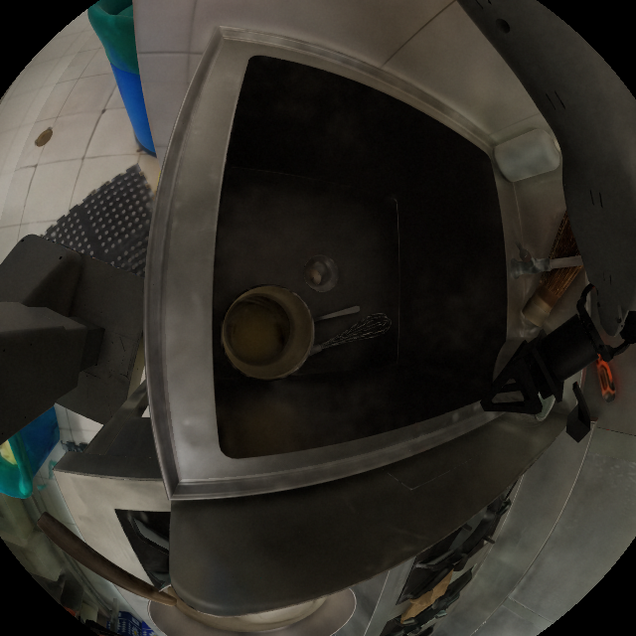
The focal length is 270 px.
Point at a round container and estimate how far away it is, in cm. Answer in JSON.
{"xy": [253, 327], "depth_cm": 56.9}
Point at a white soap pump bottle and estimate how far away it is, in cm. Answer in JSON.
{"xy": [536, 154], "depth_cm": 32.5}
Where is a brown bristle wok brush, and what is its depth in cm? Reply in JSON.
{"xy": [560, 277], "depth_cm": 35.4}
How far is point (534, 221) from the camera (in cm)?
43.0
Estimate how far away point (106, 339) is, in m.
0.626
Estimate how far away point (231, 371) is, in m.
0.566
